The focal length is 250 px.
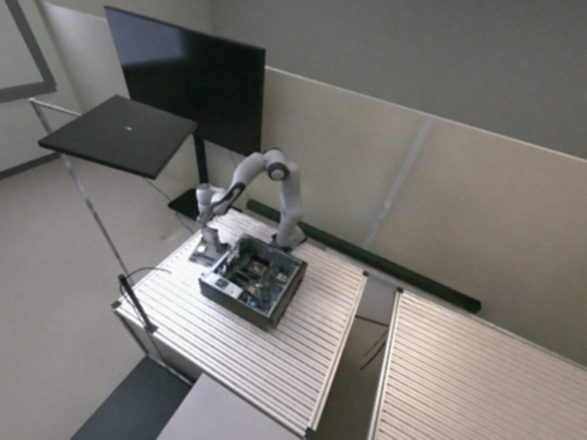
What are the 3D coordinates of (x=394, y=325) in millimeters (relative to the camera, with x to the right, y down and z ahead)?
(600, 627, 1505)

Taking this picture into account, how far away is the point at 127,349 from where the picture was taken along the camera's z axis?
76.68 inches

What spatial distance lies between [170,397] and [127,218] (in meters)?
2.126

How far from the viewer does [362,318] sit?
7.793 feet

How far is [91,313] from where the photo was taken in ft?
6.901

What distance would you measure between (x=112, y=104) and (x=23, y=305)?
6.607ft

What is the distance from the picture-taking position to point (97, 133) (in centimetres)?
105.6

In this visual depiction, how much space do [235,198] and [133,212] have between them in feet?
7.269

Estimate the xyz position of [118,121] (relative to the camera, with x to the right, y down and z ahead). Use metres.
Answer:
(-0.795, -0.448, 1.157)

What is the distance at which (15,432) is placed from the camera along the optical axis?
5.086 feet

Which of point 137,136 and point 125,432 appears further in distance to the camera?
point 125,432

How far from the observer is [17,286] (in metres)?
2.177

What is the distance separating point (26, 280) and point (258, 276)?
7.285ft

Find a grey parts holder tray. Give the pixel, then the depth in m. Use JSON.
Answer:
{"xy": [208, 251], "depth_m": 1.700}

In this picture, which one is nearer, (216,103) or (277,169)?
(277,169)

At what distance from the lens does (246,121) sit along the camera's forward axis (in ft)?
6.719

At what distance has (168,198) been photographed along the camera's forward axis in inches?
125.93

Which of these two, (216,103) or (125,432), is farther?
(216,103)
